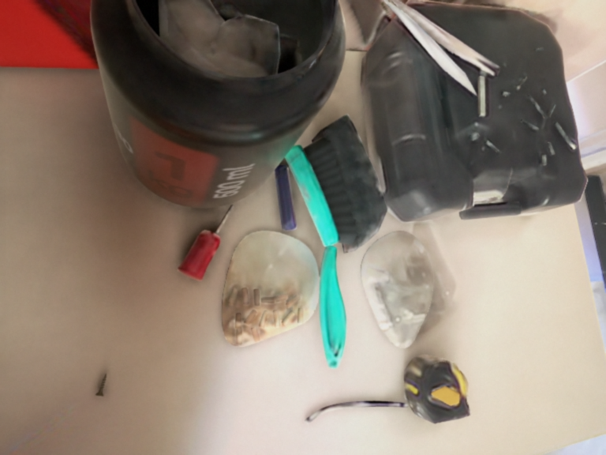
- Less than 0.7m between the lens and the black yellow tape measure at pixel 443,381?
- yes
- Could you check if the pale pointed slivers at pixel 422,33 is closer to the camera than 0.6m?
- yes
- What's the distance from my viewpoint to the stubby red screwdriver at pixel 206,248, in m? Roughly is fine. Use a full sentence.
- The camera sees the stubby red screwdriver at pixel 206,248 at a depth of 0.40m.
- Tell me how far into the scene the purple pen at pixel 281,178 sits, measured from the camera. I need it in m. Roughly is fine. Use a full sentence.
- The purple pen at pixel 281,178 sits 0.44m from the camera.
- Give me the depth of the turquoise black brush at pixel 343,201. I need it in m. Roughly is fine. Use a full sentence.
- From the lens, the turquoise black brush at pixel 343,201 is about 0.42m away.
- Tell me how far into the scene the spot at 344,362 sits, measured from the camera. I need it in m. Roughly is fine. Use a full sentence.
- The camera is separated from the spot at 344,362 by 0.44m.
